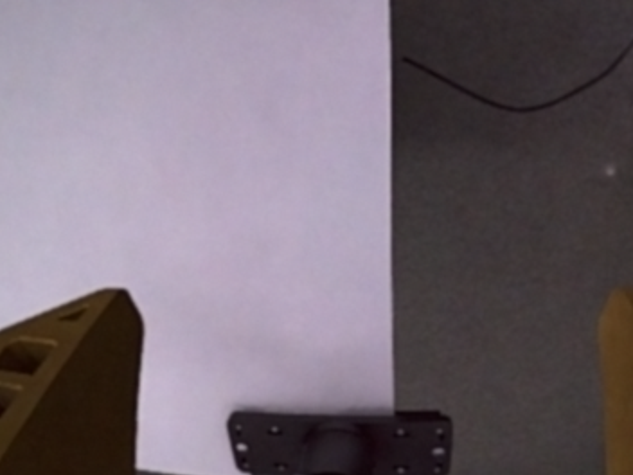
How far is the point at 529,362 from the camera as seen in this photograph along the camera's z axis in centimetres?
113.1

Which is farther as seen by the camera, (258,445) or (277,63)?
(258,445)

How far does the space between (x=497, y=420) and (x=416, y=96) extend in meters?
0.774

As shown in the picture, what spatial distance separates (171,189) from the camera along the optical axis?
0.414 metres

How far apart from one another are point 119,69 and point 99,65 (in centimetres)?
1.8

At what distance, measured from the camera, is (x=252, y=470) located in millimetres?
481

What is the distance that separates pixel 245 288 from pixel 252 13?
0.693 ft

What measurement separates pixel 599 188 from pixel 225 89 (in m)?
0.870

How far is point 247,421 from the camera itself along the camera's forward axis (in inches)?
18.11

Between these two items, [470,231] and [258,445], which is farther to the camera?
[470,231]

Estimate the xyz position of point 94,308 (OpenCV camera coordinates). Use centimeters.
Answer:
(-4.2, 1.4, 9.7)

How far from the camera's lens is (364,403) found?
45.5cm

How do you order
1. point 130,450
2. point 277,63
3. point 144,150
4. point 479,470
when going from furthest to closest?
point 479,470, point 144,150, point 277,63, point 130,450

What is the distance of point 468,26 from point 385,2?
656 millimetres

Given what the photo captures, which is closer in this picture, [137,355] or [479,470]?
[137,355]

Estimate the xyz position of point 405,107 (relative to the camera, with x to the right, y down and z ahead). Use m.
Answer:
(0.164, -0.244, 0.984)

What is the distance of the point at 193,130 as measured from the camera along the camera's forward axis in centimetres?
39.5

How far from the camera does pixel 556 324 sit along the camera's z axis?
1.092 metres

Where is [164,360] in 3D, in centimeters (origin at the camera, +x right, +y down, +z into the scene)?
(-13.8, 11.0, 46.9)

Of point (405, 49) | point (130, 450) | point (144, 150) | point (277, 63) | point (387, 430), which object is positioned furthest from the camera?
point (405, 49)

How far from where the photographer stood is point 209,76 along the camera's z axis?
0.380 meters

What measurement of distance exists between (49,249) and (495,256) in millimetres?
856

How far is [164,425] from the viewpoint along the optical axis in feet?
1.627
